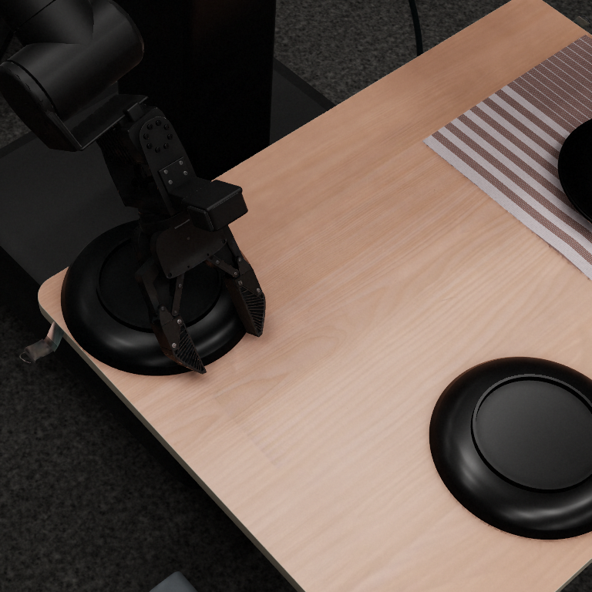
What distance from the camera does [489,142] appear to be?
5.026 feet

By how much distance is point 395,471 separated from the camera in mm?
1259

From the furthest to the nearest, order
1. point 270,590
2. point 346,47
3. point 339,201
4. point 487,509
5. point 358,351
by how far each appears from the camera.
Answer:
point 346,47 → point 270,590 → point 339,201 → point 358,351 → point 487,509

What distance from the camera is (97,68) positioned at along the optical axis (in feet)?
3.807

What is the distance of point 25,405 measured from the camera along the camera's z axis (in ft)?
6.368

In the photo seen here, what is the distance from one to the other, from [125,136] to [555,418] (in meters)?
0.507

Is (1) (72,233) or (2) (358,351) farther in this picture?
(1) (72,233)

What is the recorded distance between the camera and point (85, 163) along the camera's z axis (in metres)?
1.892

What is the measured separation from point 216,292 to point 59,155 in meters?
0.651

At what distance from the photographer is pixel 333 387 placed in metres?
1.314

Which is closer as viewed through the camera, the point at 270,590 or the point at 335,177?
the point at 335,177

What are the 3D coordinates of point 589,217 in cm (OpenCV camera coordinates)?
(32.8, -8.8, 142.9)

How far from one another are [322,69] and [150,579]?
3.511 ft

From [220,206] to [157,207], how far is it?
9.8 centimetres

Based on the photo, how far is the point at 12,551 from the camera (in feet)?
5.897

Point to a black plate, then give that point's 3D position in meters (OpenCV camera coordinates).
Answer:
(533, 455), at (0.233, 0.156, 1.251)

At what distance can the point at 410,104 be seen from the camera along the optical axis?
156.8 cm

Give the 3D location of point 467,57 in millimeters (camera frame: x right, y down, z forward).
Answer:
(218, -303, 1624)
